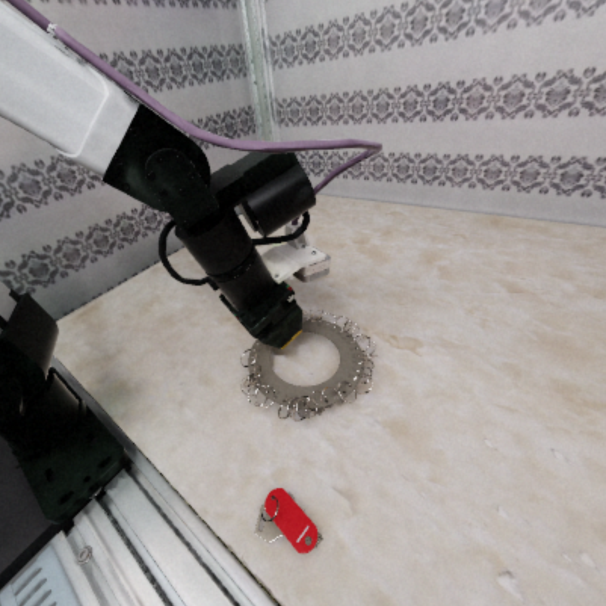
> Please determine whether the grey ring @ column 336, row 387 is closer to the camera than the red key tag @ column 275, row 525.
No.
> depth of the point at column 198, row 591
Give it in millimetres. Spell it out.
Two hundred twenty-eight millimetres.
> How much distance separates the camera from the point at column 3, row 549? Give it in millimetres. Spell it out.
Two hundred thirty-three millimetres.
